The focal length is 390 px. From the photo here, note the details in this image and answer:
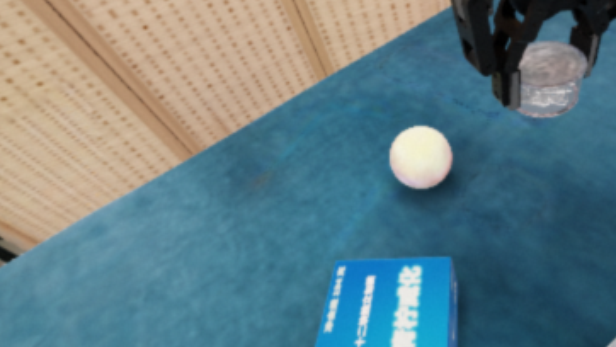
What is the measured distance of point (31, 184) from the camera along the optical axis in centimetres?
125.5

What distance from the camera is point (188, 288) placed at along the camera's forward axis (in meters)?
0.441

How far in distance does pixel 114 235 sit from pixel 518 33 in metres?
0.491

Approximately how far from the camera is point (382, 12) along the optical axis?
1.177 meters

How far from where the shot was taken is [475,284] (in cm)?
30.6

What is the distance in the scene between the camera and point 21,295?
1.754 feet

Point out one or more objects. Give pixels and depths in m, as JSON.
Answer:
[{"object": "white ball", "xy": [412, 159], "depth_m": 0.357}, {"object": "blue cookie box", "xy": [373, 330], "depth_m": 0.273}]

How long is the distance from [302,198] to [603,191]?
31.3cm

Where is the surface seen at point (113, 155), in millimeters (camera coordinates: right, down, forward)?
(-463, -45, 1253)

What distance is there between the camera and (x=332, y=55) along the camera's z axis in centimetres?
128.1

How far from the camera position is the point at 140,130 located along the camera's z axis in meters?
1.222

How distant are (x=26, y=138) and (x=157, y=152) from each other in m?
0.261

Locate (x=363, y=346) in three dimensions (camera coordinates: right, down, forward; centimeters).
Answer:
(4.5, 11.9, 26.9)

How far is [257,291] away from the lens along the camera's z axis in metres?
0.401

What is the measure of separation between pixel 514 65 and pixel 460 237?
6.62 inches
